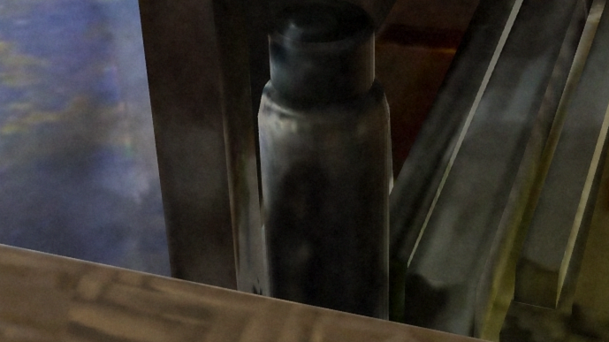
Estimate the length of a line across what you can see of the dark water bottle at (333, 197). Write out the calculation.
Real span ≈ 7.0 cm
Endpoints: (262, 197), (388, 197)
Span in pixels = 388 − 262 = 126 px
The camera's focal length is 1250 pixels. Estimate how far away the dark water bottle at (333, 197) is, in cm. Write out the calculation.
Depth = focal length × real span ÷ span in pixels = 1250 × 7.0 ÷ 126 = 69.4 cm
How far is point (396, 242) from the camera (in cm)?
81.0
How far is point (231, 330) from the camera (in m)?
0.346
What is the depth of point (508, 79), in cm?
95.1
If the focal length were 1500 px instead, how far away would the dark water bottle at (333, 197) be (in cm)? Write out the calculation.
Depth = focal length × real span ÷ span in pixels = 1500 × 7.0 ÷ 126 = 83.3 cm
